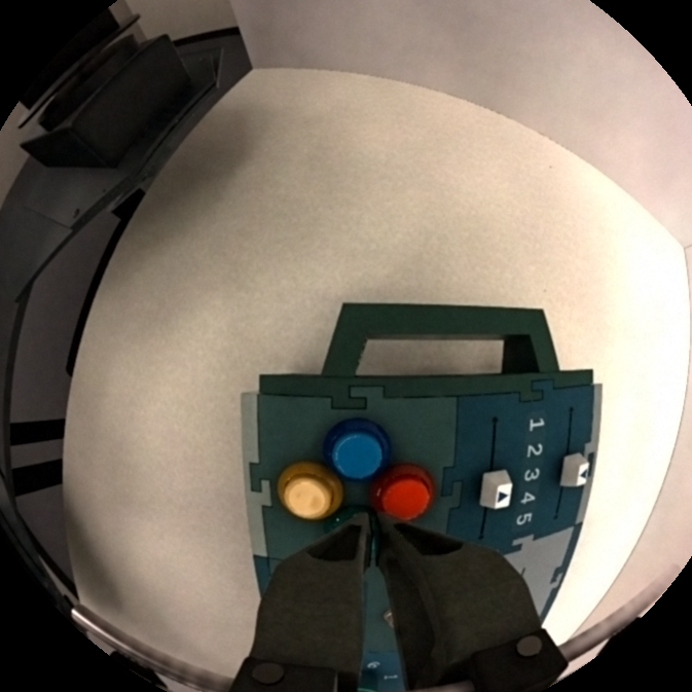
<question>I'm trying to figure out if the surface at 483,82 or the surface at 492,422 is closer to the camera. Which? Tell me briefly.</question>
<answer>It's the surface at 492,422.</answer>
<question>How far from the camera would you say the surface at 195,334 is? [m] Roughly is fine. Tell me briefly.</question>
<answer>Close to 0.22 metres.</answer>
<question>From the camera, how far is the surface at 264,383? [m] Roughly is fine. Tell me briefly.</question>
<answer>It's 0.14 metres away.</answer>
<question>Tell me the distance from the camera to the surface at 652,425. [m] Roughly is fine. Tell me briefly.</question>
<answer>I'd say 0.19 metres.</answer>
